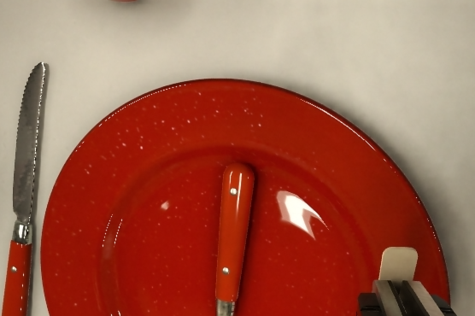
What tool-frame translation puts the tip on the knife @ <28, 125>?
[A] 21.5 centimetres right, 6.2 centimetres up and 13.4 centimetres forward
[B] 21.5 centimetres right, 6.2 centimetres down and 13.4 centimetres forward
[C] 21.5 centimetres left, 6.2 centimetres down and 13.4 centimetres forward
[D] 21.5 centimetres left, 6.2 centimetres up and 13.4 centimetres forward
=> [D] 21.5 centimetres left, 6.2 centimetres up and 13.4 centimetres forward
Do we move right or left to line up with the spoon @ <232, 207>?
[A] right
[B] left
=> [B] left
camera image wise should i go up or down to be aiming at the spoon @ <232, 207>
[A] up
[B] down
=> [A] up
